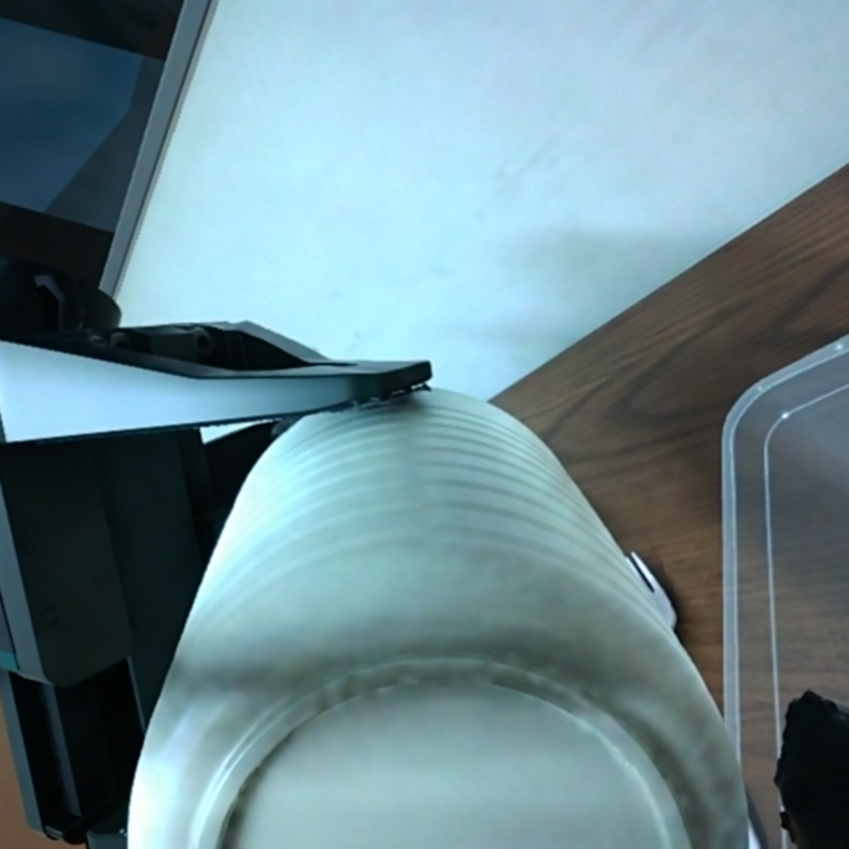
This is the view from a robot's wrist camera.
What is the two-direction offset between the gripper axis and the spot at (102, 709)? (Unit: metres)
left by 0.066, down by 0.051
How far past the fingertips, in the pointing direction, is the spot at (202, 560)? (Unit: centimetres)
9.7
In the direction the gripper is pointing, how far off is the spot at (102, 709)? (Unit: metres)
0.079
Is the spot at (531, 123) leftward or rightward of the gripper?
right
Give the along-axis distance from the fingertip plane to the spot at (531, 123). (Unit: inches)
15.8
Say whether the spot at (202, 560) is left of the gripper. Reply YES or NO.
YES
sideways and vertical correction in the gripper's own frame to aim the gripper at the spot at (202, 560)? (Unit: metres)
left by 0.045, down by 0.021
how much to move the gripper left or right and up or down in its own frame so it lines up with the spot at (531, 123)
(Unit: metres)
right by 0.098, up by 0.145
